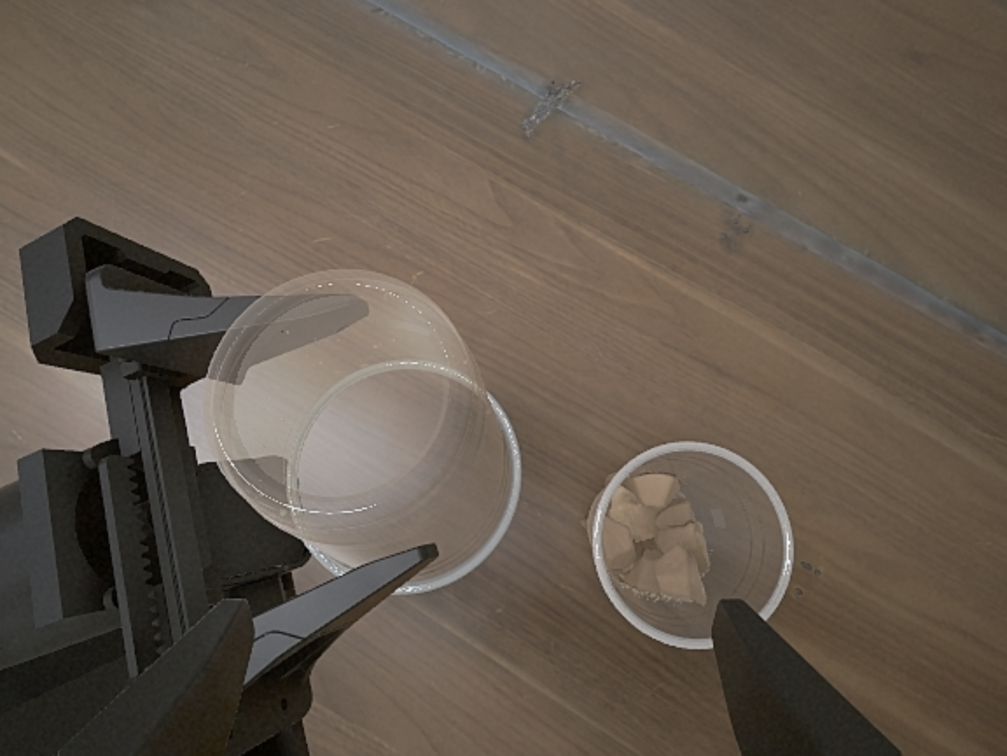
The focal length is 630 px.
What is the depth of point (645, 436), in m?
0.429
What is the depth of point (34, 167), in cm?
45.6
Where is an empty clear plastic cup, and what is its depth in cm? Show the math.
Pixel: (338, 354)
Opposite edges: (274, 524), (461, 337)
Apparent size = sqrt((461 - 274)^2 + (524 - 337)^2) = 264 px
True size ≈ 5.7 cm
Distance from the camera = focal length * true size / apparent size = 630 * 5.7 / 264 = 13.6 cm
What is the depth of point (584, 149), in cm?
46.4
